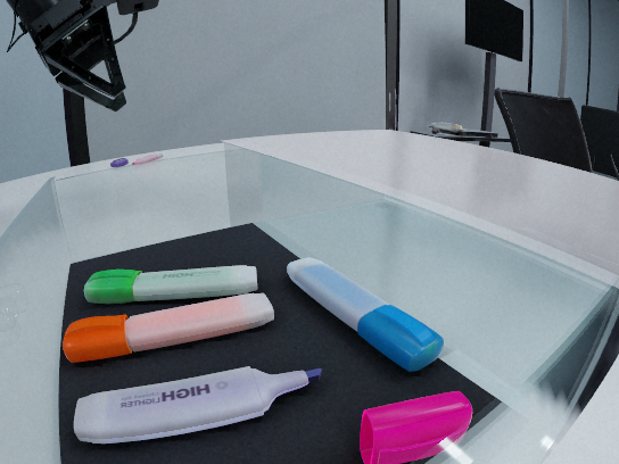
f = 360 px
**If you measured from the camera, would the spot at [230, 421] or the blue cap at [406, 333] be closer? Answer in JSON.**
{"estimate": "spot at [230, 421]"}

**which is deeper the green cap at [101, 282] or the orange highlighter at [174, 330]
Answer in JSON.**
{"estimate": "green cap"}

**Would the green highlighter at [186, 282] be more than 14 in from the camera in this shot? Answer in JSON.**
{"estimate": false}

